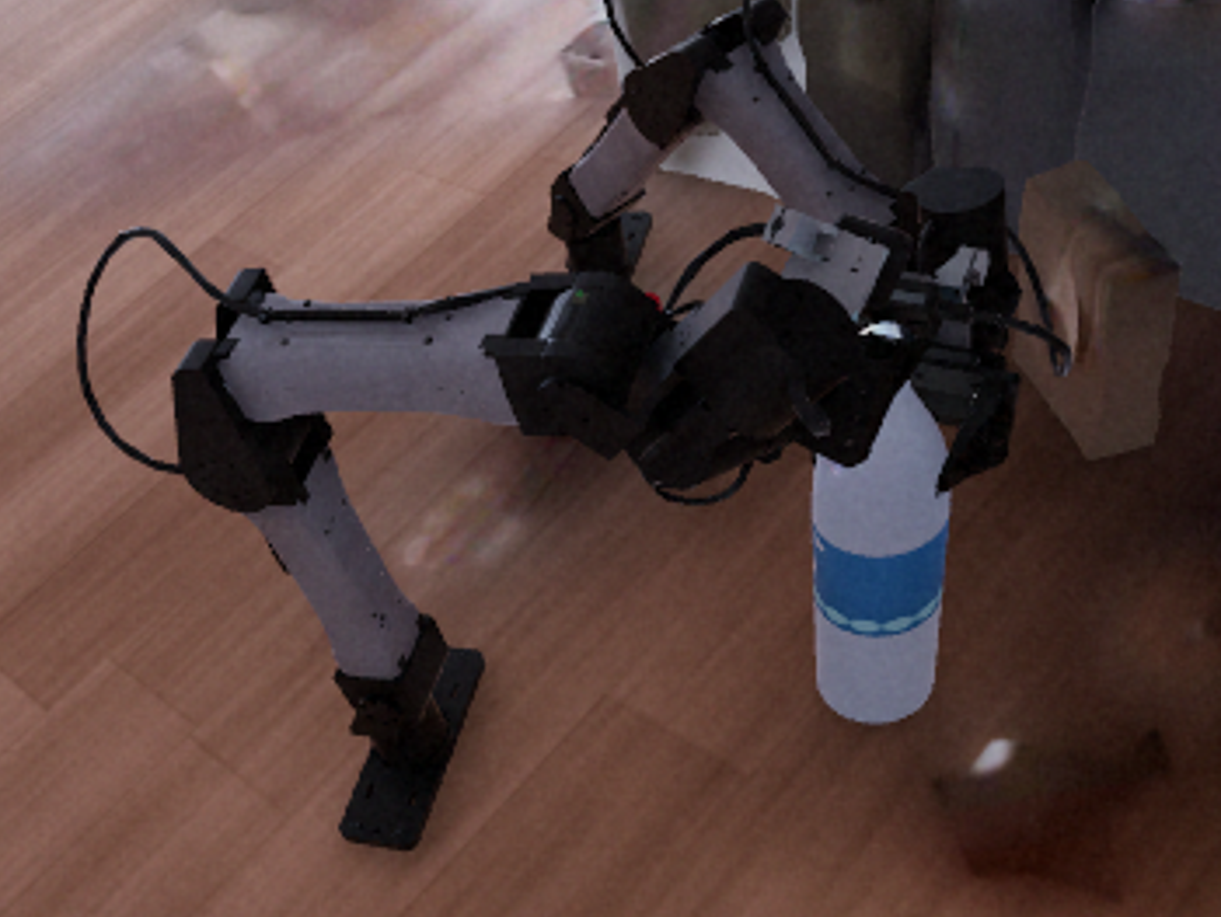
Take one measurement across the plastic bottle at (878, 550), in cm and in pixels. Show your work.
Actual size ≈ 8.8 cm
Edges: (812, 550), (944, 550)
Size in the image = 944 − 812 = 132 px
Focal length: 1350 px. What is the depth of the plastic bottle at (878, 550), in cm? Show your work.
Distance from the camera = focal length × actual size ÷ size in the image = 1350 × 8.8 ÷ 132 = 90.0 cm
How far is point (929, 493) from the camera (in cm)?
88.1
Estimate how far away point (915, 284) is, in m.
0.868
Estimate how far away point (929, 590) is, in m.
0.956
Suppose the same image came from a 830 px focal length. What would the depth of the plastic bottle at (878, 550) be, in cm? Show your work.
Distance from the camera = focal length × actual size ÷ size in the image = 830 × 8.8 ÷ 132 = 55.3 cm
